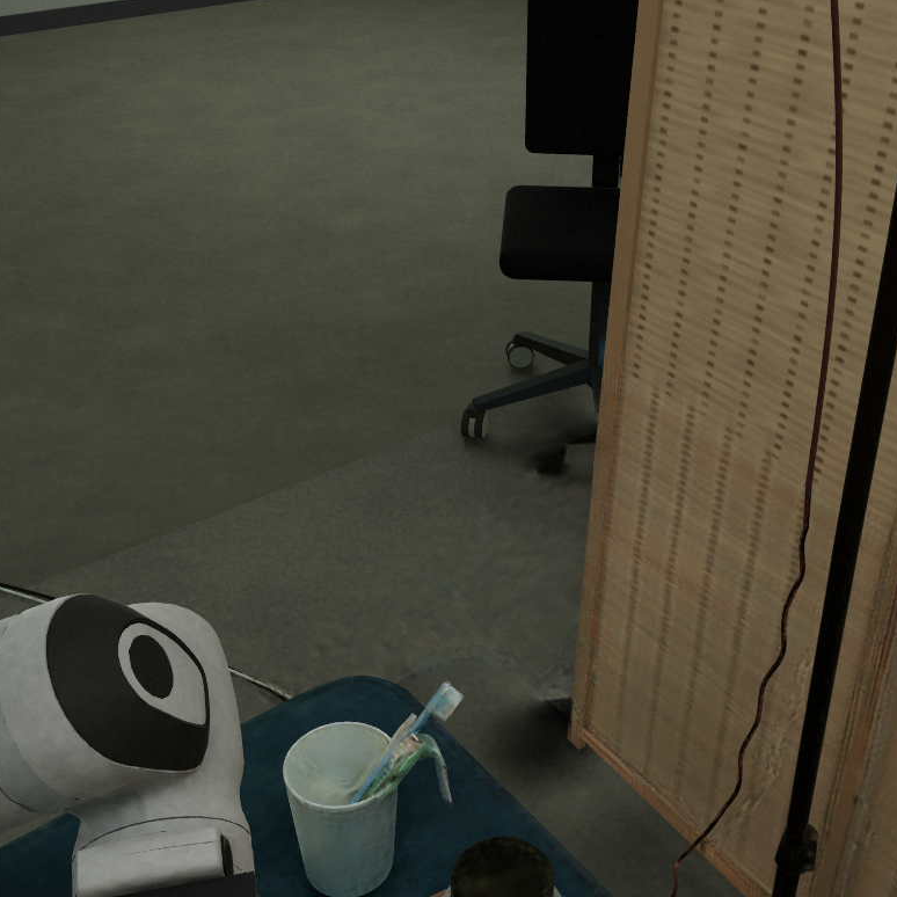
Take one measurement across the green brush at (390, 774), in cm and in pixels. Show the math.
Real size: about 4.8 cm
Opposite edges: (375, 796), (417, 738)
Apparent size = sqrt((417 - 375)^2 + (796 - 738)^2) = 72 px
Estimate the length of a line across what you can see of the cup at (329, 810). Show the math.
Real size: about 7.1 cm
Opposite edges: (292, 814), (396, 804)
Apparent size = sqrt((396 - 292)^2 + (814 - 804)^2) = 104 px
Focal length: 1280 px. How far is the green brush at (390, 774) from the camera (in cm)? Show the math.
Distance from the camera = focal length * real size / apparent size = 1280 * 4.8 / 72 = 85.3 cm
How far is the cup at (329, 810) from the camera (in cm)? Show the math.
Distance from the camera = focal length * real size / apparent size = 1280 * 7.1 / 104 = 87.4 cm
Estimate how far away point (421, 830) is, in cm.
97.1
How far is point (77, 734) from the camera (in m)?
0.570
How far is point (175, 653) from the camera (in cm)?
63.4
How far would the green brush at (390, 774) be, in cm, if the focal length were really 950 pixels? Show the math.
Distance from the camera = focal length * real size / apparent size = 950 * 4.8 / 72 = 63.3 cm
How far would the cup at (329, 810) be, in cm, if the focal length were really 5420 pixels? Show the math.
Distance from the camera = focal length * real size / apparent size = 5420 * 7.1 / 104 = 370.0 cm
